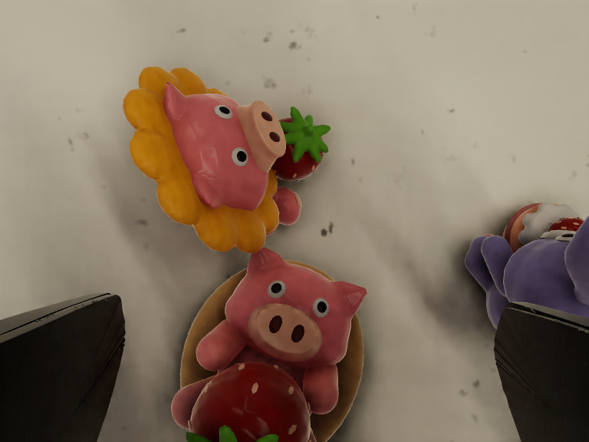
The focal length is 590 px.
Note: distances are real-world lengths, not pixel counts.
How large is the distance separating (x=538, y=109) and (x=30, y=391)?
0.19 metres

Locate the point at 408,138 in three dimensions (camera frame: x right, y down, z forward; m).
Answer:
(0.041, -0.029, 0.210)

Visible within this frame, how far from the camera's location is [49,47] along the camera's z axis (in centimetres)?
21.1

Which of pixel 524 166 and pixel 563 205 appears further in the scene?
pixel 524 166

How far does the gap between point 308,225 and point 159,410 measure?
0.251 ft

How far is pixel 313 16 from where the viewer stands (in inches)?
8.58

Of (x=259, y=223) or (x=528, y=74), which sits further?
(x=528, y=74)

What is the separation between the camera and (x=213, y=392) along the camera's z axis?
141 mm

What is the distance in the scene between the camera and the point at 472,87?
0.21 m

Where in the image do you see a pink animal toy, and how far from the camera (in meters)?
(255, 388), 0.139 meters

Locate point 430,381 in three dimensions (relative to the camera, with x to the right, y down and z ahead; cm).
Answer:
(4.5, 5.3, 19.2)

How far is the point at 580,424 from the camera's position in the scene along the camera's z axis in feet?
0.30

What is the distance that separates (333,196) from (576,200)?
0.283ft

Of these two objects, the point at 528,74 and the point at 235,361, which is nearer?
the point at 235,361

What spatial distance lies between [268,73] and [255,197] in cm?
6.8

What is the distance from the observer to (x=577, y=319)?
0.10 metres

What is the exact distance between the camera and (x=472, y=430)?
0.622ft

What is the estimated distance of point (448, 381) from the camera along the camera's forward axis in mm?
192
